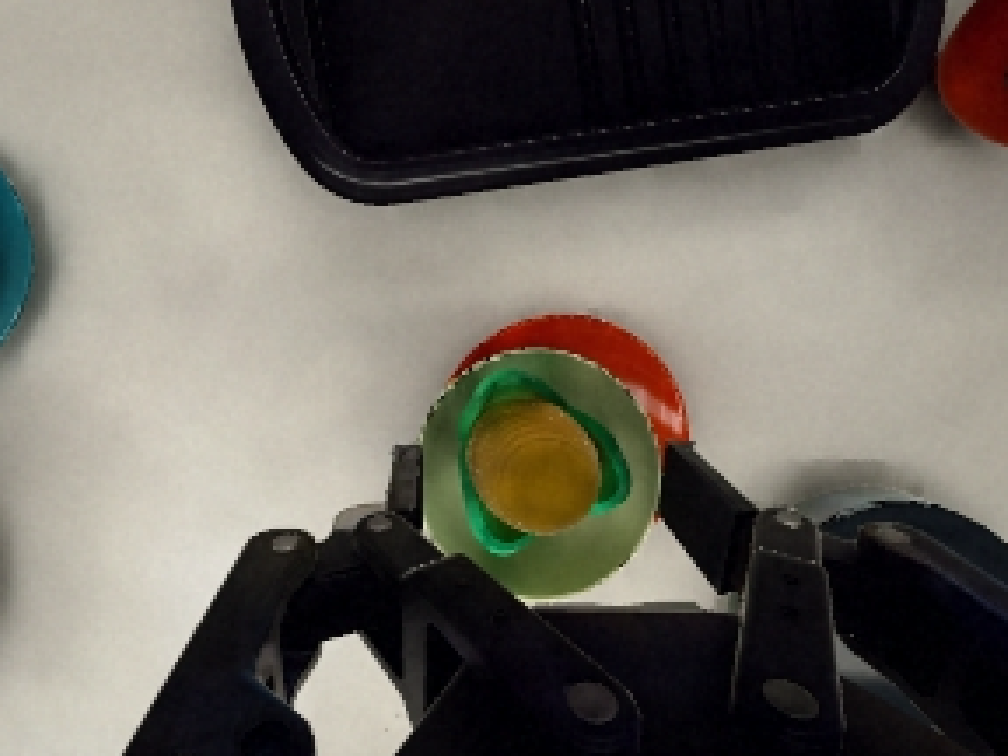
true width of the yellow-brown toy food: 4.8 centimetres
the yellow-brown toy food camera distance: 14.2 centimetres
